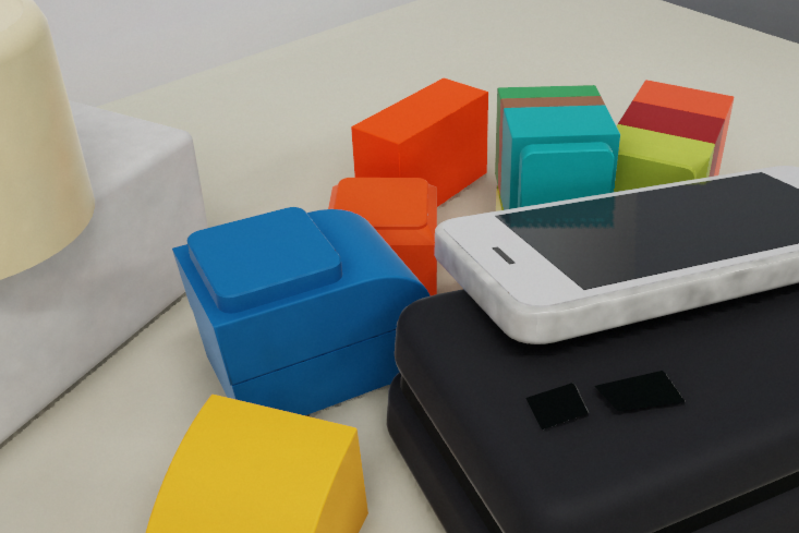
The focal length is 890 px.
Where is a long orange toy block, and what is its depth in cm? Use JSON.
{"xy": [409, 130], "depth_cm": 27.6}
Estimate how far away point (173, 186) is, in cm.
23.8
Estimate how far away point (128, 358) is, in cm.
23.3
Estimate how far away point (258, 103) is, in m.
0.361
